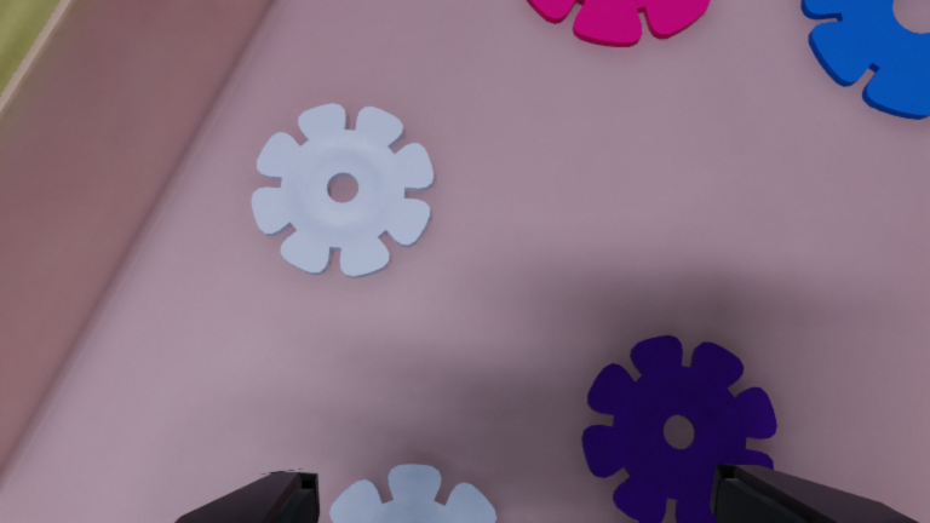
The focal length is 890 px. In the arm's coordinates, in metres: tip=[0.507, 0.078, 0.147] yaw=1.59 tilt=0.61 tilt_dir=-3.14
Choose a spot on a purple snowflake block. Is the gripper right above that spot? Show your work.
Purple snowflake block: pixel (633, 417)
Spot straight below the gripper: (502, 484)
Error right in the picture ≈ 0.021 m
Error up in the picture ≈ 0.011 m
Picture right, in the arm's axes = (cos(yaw), sin(yaw)) = (cos(1.59), sin(1.59)) = (-0.019, 1.000)
Picture up, in the arm's axes = (-sin(yaw), cos(yaw)) = (-1.000, -0.019)
Move = error right × picture right + error up × picture up = 0.021 × (-0.019, 1.000) + 0.011 × (-1.000, -0.019) = (-0.011, 0.021) m
New position = tip + move = (0.507, 0.078) + (-0.011, 0.021) = (0.496, 0.099) m
Distance to move = √((-0.011)² + 0.021²) = 0.024 m
Lined up (within 0.02 m)? 0.024 ≥ 0.02, so no
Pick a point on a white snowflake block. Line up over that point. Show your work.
White snowflake block: pixel (379, 177)
Spot straight below the gripper: (502, 484)
Error right in the picture ≈ -0.022 m
Error up in the picture ≈ 0.052 m
Picture right, in the arm's axes = (cos(yaw), sin(yaw)) = (cos(1.59), sin(1.59)) = (-0.019, 1.000)
Picture up, in the arm's axes = (-sin(yaw), cos(yaw)) = (-1.000, -0.019)
Move = error right × picture right + error up × picture up = -0.022 × (-0.019, 1.000) + 0.052 × (-1.000, -0.019) = (-0.052, -0.023) m
New position = tip + move = (0.507, 0.078) + (-0.052, -0.023) = (0.455, 0.055) m
Distance to move = √((-0.052)² + (-0.023)²) = 0.057 m
Lined up already (within 0.02 m)? 0.057 ≥ 0.02, so no
